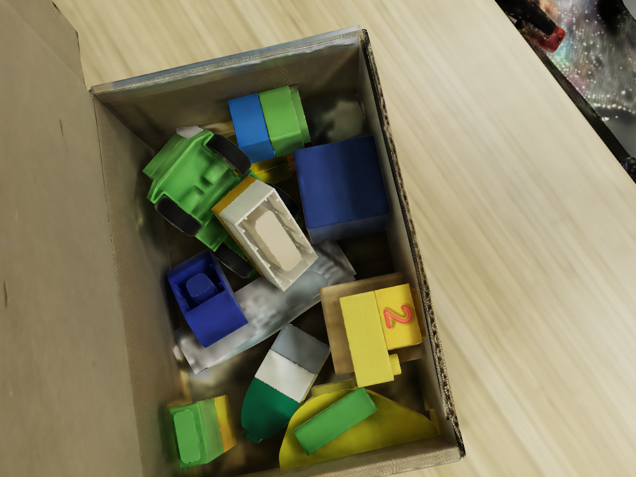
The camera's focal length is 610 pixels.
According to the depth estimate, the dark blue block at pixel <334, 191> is 37 centimeters from the camera.
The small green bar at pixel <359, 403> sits 35 centimeters from the camera.
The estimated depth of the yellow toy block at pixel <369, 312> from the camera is 32 centimeters.
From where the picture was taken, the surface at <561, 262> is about 41 centimeters away.
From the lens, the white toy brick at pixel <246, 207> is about 35 centimeters away.
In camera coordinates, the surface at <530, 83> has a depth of 44 centimeters.
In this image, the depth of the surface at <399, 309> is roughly 32 centimeters.
